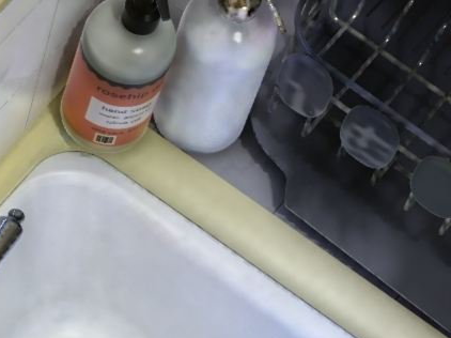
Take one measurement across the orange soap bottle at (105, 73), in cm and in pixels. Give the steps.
Actual size ≈ 6.5 cm
Endpoints: (73, 62), (159, 94)
Size in pixels = √((159 - 73)² + (94 - 62)²) = 92 px
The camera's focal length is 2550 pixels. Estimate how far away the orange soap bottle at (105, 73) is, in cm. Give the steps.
Depth = focal length × actual size / size in pixels = 2550 × 6.5 / 92 = 180.2 cm
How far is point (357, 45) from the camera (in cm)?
192.8
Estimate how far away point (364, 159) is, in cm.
178.4
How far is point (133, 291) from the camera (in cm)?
194.2
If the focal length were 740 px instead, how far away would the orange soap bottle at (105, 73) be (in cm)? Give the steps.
Depth = focal length × actual size / size in pixels = 740 × 6.5 / 92 = 52.3 cm
